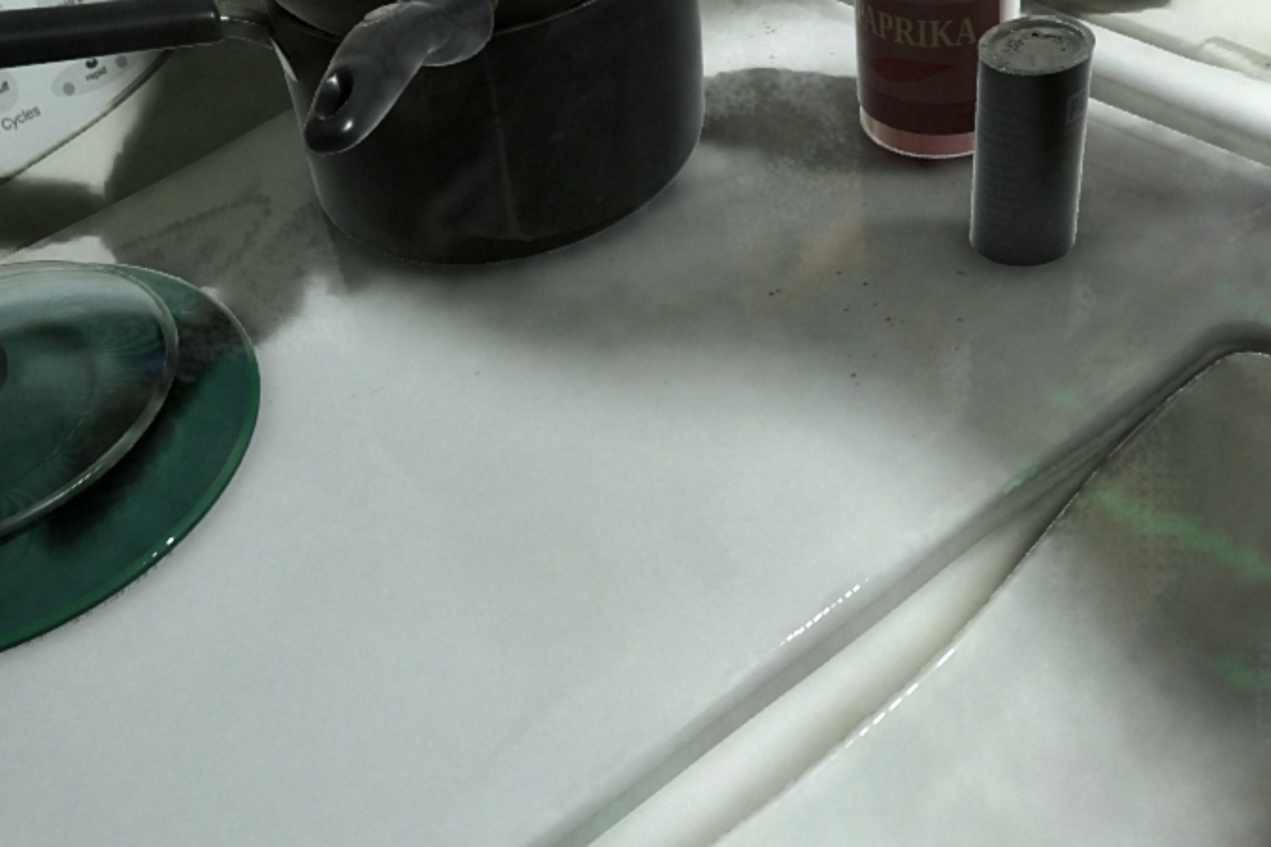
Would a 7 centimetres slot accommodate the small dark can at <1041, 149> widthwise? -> yep
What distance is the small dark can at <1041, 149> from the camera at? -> 64.3 centimetres
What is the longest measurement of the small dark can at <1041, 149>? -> 9.7 centimetres
